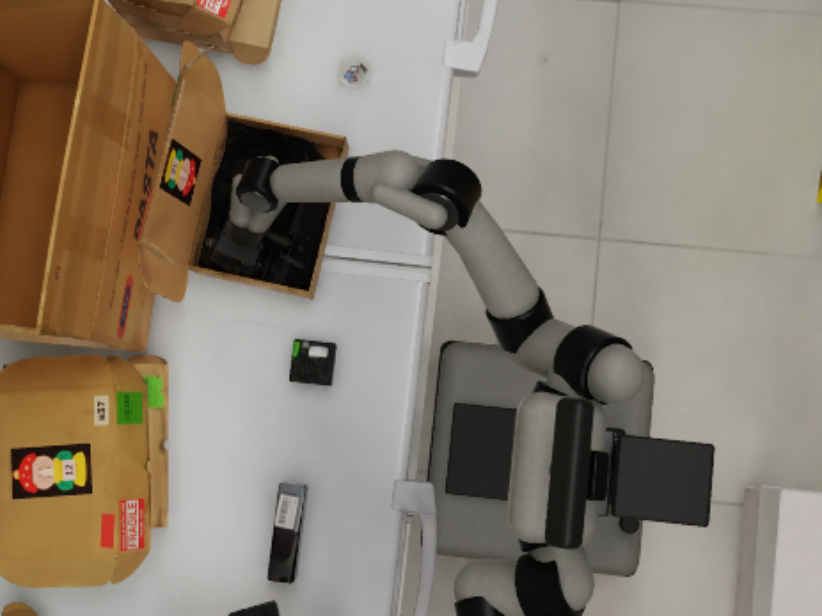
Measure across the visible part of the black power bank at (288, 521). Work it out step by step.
Actual size: about 15.6 cm
Opposite edges: (281, 581), (294, 483)
Size in pixels = sqrt((294 - 281)^2 + (581 - 483)^2) = 99 px
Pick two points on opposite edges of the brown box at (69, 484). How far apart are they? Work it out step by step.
Actual size: about 35.8 cm
Opposite edges: (69, 355), (69, 587)
Size in pixels = 587 - 355 = 232 px
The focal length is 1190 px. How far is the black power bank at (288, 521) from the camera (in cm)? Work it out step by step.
Distance = focal length * actual size / size in pixels = 1190 * 15.6 / 99 = 187.5 cm
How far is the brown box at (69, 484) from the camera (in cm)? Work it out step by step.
Distance = focal length * actual size / size in pixels = 1190 * 35.8 / 232 = 183.6 cm
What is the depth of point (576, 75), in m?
2.898
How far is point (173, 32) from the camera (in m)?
1.983
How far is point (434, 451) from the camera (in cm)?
264.1
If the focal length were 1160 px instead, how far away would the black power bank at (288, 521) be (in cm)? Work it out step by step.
Distance = focal length * actual size / size in pixels = 1160 * 15.6 / 99 = 182.8 cm
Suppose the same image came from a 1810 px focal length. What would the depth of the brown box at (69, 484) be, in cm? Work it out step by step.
Distance = focal length * actual size / size in pixels = 1810 * 35.8 / 232 = 279.3 cm
